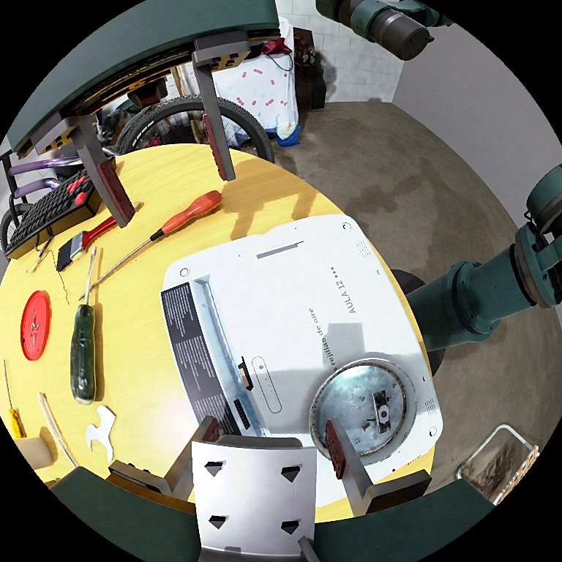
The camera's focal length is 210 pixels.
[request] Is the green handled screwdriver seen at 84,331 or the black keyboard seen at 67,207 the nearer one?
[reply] The green handled screwdriver.
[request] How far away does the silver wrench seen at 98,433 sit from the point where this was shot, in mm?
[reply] 138 millimetres.
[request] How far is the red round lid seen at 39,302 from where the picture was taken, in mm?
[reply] 193 millimetres.
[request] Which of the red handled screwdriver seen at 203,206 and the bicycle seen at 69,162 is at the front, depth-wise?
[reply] The red handled screwdriver.
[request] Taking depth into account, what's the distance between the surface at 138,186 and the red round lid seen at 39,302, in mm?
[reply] 271 millimetres.
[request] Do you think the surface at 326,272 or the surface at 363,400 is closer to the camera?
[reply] The surface at 363,400.
